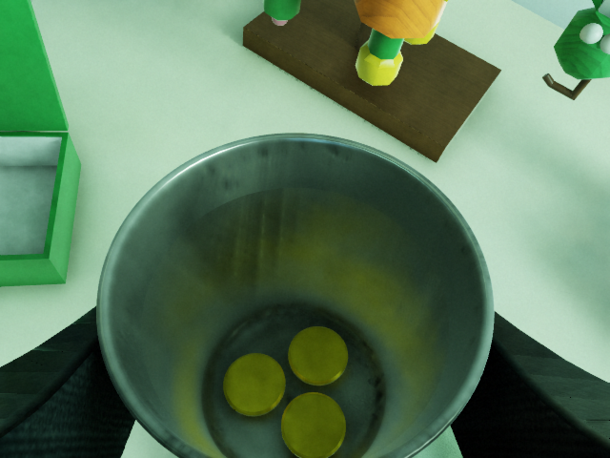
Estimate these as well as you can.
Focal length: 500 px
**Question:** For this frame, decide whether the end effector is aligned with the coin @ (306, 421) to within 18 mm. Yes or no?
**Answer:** no

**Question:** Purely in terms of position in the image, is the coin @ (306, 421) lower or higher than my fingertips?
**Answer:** The coin @ (306, 421) is lower in the image.

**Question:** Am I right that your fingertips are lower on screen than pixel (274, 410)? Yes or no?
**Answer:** No.

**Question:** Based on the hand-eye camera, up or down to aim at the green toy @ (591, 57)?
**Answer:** Up, as the camera sees it.

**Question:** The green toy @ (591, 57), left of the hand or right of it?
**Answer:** Hmm, right.

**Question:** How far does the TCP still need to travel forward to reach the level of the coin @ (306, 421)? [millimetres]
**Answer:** I'd say 8 mm.

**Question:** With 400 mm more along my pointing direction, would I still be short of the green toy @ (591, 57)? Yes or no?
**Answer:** no

